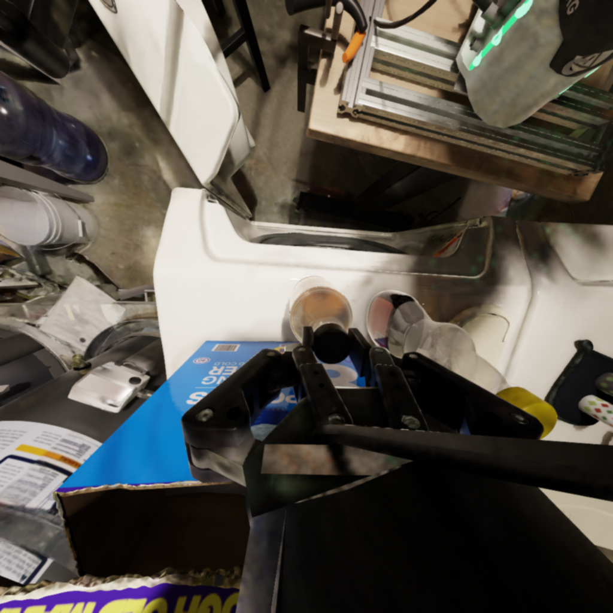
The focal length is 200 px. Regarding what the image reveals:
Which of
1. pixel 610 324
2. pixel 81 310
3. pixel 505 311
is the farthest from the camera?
pixel 81 310

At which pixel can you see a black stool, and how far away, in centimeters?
(252, 40), 78.5 centimeters

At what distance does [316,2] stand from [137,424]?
56.2cm

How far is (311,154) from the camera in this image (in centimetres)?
109.5

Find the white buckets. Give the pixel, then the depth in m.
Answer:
(63, 223), 0.952 m

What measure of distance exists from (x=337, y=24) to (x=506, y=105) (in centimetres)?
26.9

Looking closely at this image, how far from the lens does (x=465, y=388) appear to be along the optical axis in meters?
0.09

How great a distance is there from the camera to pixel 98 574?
169 millimetres

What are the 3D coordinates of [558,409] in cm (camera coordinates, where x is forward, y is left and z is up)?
(44.1, -54.3, -22.1)

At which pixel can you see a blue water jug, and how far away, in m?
(54, 137), 0.804 m

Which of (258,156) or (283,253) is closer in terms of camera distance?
(283,253)

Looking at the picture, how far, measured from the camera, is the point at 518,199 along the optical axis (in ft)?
3.97

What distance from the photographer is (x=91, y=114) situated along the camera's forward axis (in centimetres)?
100.1

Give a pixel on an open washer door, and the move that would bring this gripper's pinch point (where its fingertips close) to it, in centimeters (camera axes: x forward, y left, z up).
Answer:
(211, 139), offset (15.6, 17.2, 29.2)

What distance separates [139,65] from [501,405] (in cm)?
58.5

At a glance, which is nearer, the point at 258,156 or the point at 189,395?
the point at 189,395

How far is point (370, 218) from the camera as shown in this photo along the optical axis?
1.06 meters

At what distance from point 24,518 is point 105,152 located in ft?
4.62

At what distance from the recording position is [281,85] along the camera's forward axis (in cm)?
101.1

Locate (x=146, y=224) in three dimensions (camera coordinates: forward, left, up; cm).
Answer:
(114.1, 89.0, 45.9)

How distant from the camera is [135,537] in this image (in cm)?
21.1
